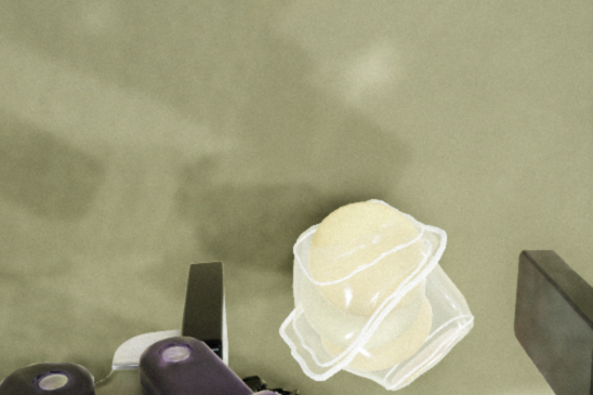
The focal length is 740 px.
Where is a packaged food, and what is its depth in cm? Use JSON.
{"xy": [371, 288], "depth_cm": 15.1}
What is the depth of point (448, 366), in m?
0.212
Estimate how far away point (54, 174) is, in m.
0.172
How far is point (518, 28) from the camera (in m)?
0.155
